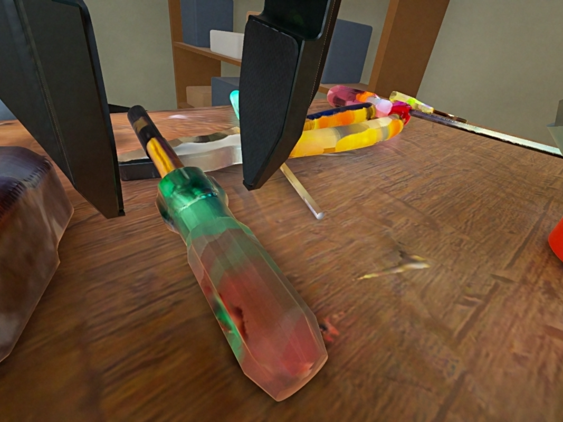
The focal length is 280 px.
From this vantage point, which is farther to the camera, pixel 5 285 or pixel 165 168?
pixel 165 168

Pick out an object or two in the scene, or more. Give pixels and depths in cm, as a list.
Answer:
- green-red screwdriver [274, 321]: 6.7 cm
- green screwdriver [319, 211]: 13.8 cm
- yellow blue pliers [330, 132]: 18.3 cm
- multicolored screwdriver [382, 105]: 29.8 cm

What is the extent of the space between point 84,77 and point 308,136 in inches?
5.57

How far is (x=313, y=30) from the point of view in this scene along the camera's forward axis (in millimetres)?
70

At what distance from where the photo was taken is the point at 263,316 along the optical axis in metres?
0.068

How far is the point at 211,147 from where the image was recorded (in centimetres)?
16.2

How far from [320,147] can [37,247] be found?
14.6 cm

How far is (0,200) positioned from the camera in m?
0.072

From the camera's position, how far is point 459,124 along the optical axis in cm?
25.3

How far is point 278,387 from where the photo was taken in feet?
0.202

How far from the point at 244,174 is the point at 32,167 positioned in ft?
0.218

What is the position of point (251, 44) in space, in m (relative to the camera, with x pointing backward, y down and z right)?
(-0.084, -0.049, -0.009)

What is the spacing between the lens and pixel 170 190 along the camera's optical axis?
0.098m

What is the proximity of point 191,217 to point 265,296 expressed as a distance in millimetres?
39

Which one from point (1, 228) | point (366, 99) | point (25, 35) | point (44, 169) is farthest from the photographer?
point (366, 99)

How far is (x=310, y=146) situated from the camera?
0.179 m

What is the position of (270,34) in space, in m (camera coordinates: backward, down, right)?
(-0.075, -0.047, -0.003)

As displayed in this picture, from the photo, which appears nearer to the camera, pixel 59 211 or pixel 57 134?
pixel 57 134
